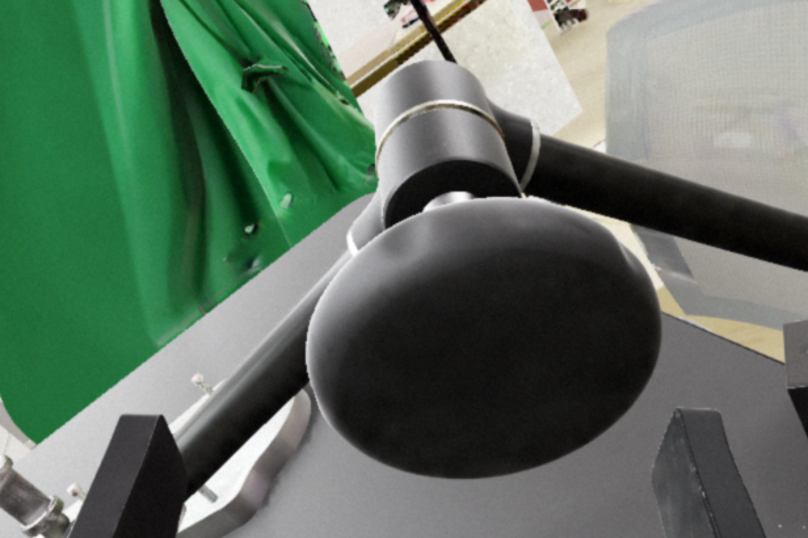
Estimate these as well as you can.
> How far is the spot at (588,496) displaced sideways from the gripper fingers? Give it in centimeters. Return JSON. Use signs: + is left.
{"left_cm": -8.0}
> what's the forward distance to the spot at (588,496) from the fingertips along the tool axis
Give it in centimeters. Return JSON.
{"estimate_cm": 11.1}
> Would you say the spot at (383,487) is less than 70 cm from the gripper's fingertips? Return JSON.
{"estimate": true}
> In this image, is the spot at (739,225) less than 27 cm from the tips of the fingers? Return JSON.
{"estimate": true}
